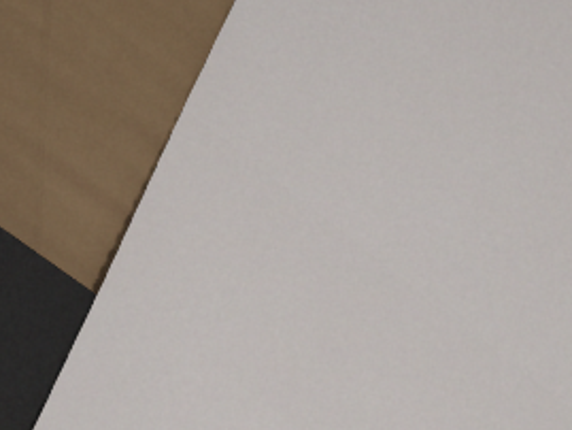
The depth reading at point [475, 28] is 990 millimeters.
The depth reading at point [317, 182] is 958 millimeters.
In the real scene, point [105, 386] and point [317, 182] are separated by 88 millimeters, point to point.
